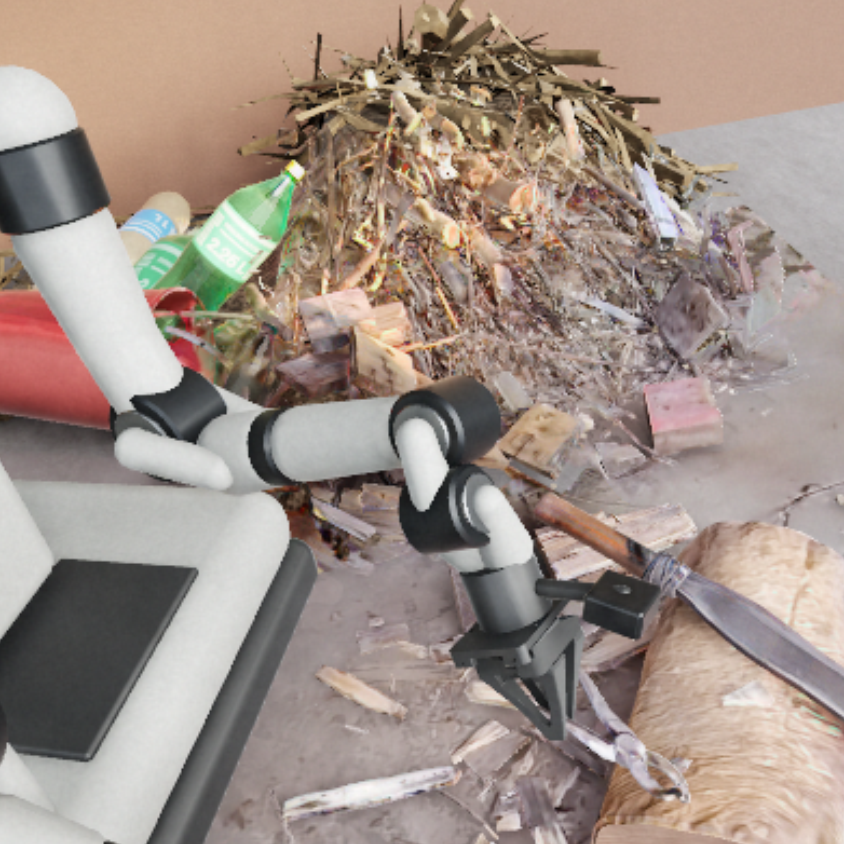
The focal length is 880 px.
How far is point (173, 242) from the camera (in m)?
1.53
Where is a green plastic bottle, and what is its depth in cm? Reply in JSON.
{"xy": [227, 262], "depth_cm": 137.3}
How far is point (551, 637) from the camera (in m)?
0.62
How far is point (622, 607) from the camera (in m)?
0.58
